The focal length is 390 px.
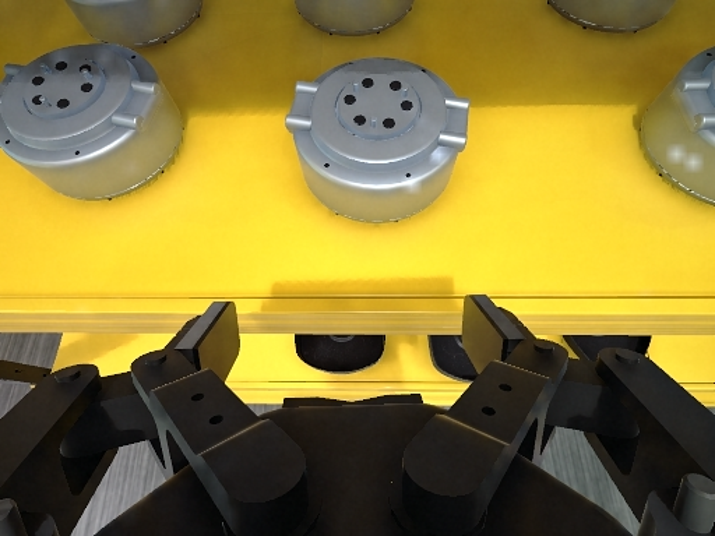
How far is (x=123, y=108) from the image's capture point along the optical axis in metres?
0.214

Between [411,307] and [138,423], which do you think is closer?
[138,423]

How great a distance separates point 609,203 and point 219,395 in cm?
24.1

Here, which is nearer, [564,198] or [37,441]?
[37,441]

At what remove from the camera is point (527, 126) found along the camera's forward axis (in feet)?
0.830

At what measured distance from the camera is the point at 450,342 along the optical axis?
1.970 ft

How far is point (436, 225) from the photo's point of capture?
22.7 cm

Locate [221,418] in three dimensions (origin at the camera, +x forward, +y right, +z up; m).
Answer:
(0.072, -0.025, -0.028)

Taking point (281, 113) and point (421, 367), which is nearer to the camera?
point (281, 113)

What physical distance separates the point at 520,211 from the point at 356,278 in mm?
105

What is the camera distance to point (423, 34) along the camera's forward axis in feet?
0.949

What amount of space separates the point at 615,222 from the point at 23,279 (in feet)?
1.120

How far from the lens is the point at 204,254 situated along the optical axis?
22.4 cm

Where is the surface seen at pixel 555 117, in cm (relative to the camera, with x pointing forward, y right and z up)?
(25.5, 13.0, 9.9)

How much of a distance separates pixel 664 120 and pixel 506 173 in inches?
3.56

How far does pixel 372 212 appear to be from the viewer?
21.4cm

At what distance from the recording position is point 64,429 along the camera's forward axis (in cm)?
8.1
